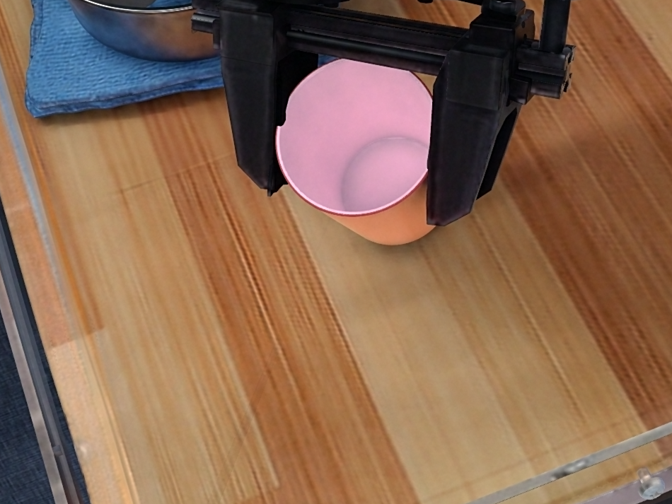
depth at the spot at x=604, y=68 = 48.8 cm
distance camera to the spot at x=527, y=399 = 42.0 cm
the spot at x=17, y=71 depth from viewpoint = 52.7 cm
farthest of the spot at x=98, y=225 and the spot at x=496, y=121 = The spot at x=98, y=225
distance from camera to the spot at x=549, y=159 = 46.9 cm
